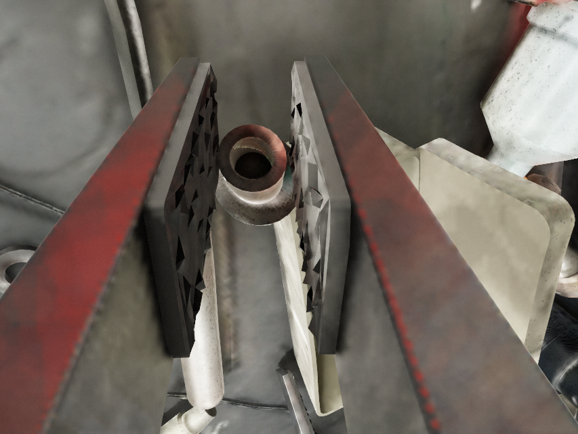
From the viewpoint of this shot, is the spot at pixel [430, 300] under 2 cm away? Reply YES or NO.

NO

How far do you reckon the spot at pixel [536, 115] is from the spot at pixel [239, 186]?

18.5 cm

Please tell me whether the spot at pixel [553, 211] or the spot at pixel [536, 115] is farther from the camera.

The spot at pixel [536, 115]

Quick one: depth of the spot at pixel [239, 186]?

8.1 cm

